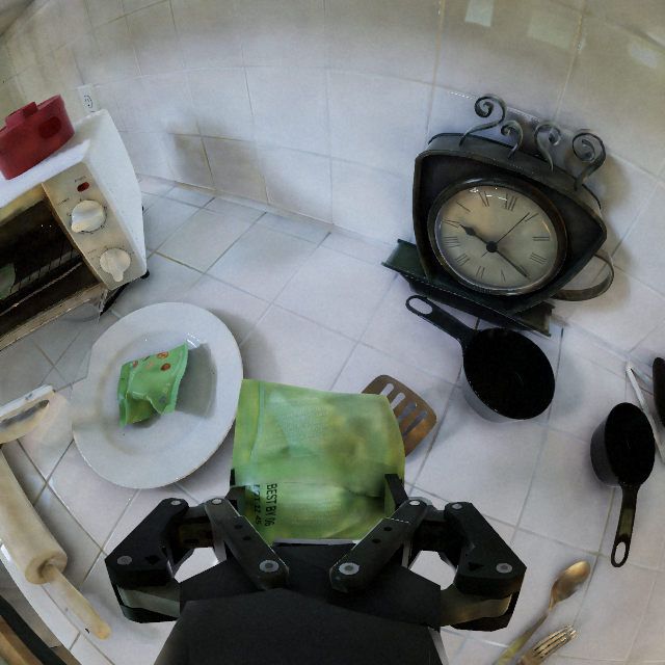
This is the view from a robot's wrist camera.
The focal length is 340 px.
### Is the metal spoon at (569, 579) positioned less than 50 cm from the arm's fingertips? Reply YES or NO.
YES

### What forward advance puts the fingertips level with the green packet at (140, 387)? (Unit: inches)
In the gripper's forward direction, the gap from the tips to the green packet at (140, 387) measures 4.0 in.

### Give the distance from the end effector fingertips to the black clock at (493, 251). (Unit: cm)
From the fingertips, the distance to the black clock at (493, 251) comes to 25.0 cm.

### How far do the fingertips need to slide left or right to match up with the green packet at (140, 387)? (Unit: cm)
I need to move sideways to line up with the green packet at (140, 387), and the move is 17.7 cm left.

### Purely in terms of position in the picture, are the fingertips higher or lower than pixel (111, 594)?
In the picture, the fingertips appear higher than pixel (111, 594).

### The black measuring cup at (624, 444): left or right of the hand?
To line up with the black measuring cup at (624, 444), the gripper must shift right.

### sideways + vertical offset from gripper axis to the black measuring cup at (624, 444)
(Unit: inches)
The in-plane displacement from the gripper axis to the black measuring cup at (624, 444) amounts to 13.6 in right and 1.5 in down.

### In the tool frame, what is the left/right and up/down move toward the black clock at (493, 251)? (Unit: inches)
To center the black clock at (493, 251) on the tool axis, the gripper moves 6.2 in right and 6.5 in up.

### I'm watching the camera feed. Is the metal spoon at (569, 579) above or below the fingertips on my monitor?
In the camera image, the metal spoon at (569, 579) is below the fingertips.

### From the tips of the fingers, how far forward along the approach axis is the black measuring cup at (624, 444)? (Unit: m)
The along-axis distance from the fingertips to the black measuring cup at (624, 444) works out to 0.088 m.

